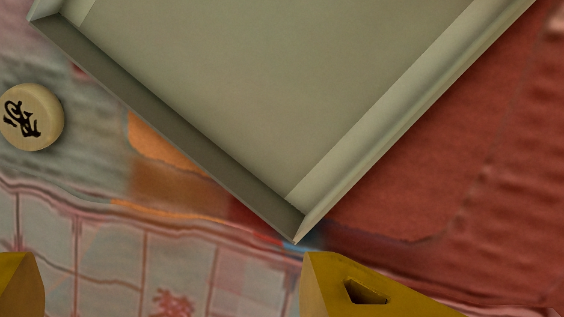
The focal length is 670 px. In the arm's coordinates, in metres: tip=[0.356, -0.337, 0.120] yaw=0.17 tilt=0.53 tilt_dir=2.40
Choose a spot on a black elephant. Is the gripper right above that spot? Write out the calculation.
Black elephant: at (24, 105)
Spot straight below the gripper: (326, 77)
Error right in the image ≈ -0.113 m
Error up in the image ≈ -0.019 m
Image right, in the arm's axes = (cos(yaw), sin(yaw)) = (cos(0.17), sin(0.17)) = (0.986, 0.169)
Image up, in the arm's axes = (-sin(yaw), cos(yaw)) = (-0.169, 0.986)
Move = error right * image right + error up * image up = -0.113 * (0.986, 0.169) + (-0.019) * (-0.169, 0.986) = (-0.108, -0.038) m
New position = tip + move = (0.356, -0.337) + (-0.108, -0.038) = (0.248, -0.375) m
Length of the move = sqrt((-0.108)^2 + (-0.038)^2) = 0.114 m
Lined up (within 0.02 m)? 0.114 >= 0.02, so no
